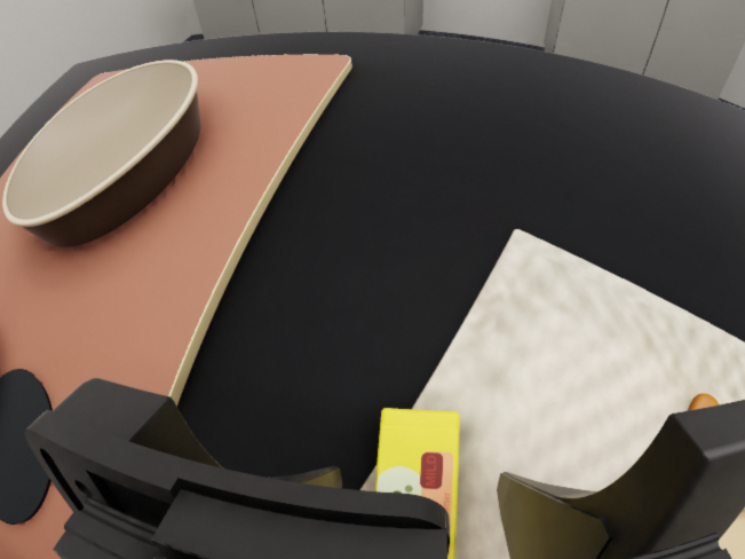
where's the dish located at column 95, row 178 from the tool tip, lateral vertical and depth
Head 25.7 centimetres to the left, 11.4 centimetres up and 12.5 centimetres forward.
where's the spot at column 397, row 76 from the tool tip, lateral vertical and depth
Head 2.9 centimetres to the left, 18.3 centimetres up and 27.7 centimetres forward.
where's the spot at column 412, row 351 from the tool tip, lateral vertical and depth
Head 0.6 centimetres to the left, 2.2 centimetres up and 6.5 centimetres forward.
